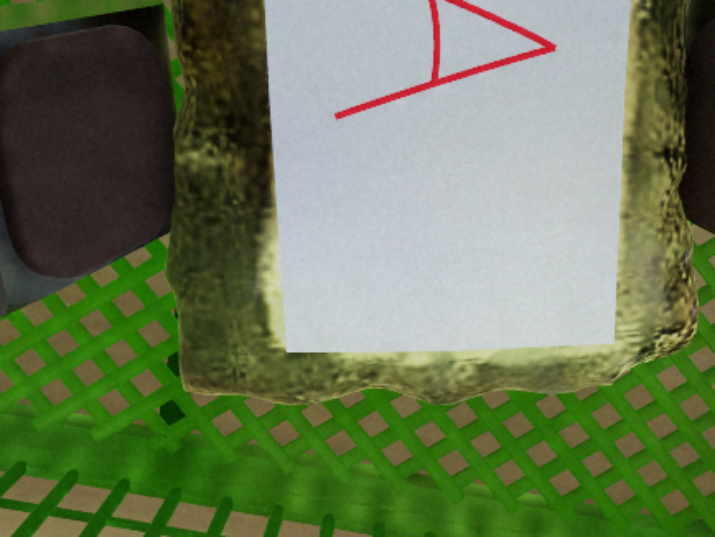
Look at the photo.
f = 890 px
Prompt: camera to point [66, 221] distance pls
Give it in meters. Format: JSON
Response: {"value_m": 0.116}

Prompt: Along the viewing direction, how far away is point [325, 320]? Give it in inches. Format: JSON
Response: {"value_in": 5.3}

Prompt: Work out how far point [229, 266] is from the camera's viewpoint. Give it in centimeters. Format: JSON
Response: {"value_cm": 13.4}

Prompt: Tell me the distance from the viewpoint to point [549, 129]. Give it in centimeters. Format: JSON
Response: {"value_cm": 12.6}

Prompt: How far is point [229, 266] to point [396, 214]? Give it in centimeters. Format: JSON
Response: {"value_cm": 2.6}

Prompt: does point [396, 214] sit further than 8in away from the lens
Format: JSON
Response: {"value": false}

